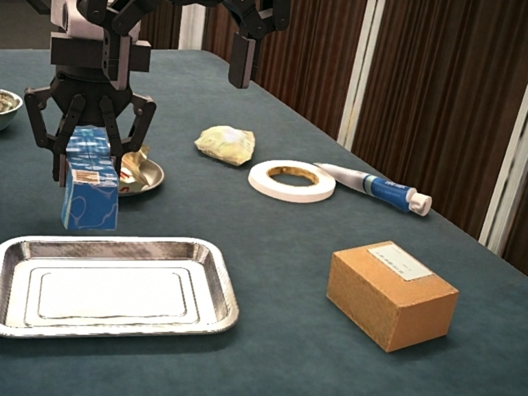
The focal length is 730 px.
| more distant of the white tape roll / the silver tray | the white tape roll |
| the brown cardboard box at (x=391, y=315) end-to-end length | 14.5 cm |
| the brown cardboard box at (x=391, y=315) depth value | 72.9 cm |
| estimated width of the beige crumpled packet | 9.2 cm |
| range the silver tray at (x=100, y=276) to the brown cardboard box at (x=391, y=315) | 31.5 cm |
